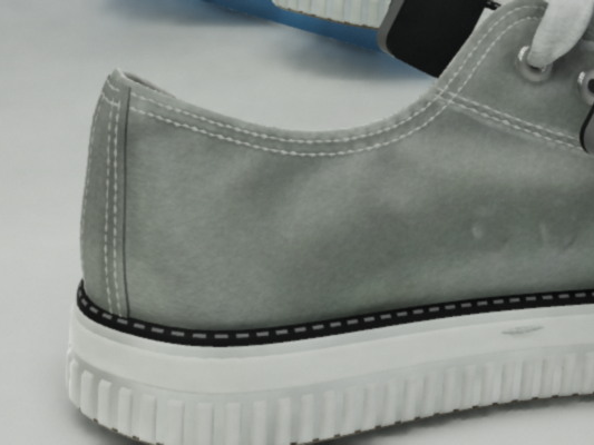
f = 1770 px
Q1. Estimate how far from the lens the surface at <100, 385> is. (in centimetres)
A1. 38.7 centimeters

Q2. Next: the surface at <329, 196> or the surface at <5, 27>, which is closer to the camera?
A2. the surface at <329, 196>

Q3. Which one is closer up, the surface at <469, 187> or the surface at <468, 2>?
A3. the surface at <469, 187>

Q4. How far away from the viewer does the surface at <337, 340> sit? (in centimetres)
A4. 38.6 centimeters

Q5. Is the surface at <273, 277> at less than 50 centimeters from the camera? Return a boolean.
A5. true

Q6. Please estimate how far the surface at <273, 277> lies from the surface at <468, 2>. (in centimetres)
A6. 11.7 centimeters

